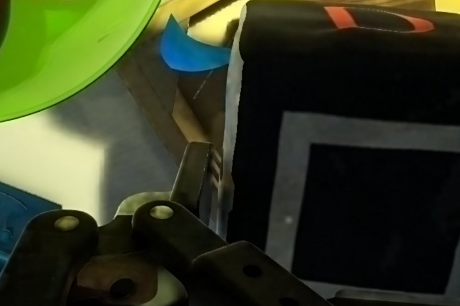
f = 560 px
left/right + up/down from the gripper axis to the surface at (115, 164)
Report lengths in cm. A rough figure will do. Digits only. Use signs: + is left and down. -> [+10, +5]
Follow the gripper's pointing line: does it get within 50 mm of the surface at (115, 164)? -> nope
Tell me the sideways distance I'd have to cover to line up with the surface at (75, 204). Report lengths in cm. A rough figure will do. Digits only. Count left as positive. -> +12
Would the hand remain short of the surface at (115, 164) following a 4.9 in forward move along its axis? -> nope
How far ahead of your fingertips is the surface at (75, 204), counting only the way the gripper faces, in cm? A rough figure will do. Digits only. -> 8
